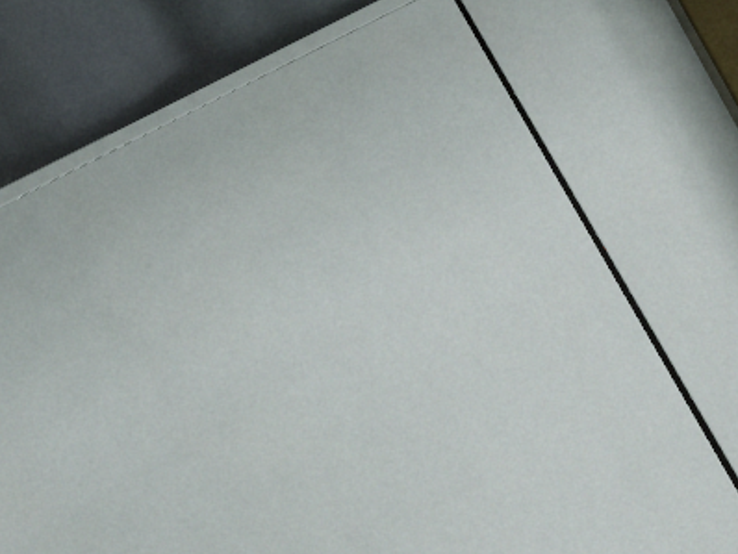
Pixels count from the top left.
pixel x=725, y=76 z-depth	96.1 cm
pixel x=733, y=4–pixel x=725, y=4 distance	0.4 cm
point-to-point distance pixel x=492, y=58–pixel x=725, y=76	15.7 cm
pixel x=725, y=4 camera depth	98.2 cm
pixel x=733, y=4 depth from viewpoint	98.1 cm
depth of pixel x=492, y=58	105.2 cm
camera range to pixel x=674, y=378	92.8 cm
